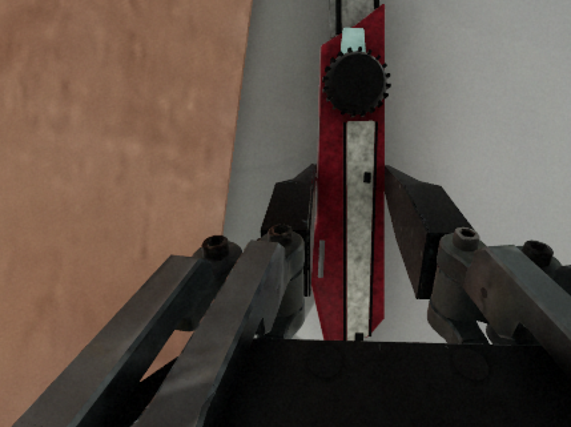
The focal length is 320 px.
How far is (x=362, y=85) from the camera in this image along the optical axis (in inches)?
4.27

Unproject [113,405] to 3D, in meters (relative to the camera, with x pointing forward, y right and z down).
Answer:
(0.043, -0.018, 0.020)

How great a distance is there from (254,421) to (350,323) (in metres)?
0.101

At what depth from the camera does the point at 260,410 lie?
0.140 ft

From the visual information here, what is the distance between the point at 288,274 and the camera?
68mm

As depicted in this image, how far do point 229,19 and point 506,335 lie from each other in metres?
0.151

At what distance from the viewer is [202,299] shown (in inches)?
2.37

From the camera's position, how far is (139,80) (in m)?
0.148

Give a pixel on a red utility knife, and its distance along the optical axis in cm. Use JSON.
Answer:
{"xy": [341, 169], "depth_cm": 12.4}

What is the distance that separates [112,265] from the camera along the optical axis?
165 mm

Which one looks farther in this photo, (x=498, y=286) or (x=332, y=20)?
(x=332, y=20)

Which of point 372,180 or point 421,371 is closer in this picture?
point 421,371

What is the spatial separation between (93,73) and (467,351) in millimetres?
174

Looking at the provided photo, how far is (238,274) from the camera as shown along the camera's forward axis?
54 millimetres

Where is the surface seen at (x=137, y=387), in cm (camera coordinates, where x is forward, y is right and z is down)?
(4.6, -1.7, 2.0)

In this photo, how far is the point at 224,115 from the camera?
146 millimetres

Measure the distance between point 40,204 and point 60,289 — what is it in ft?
0.131
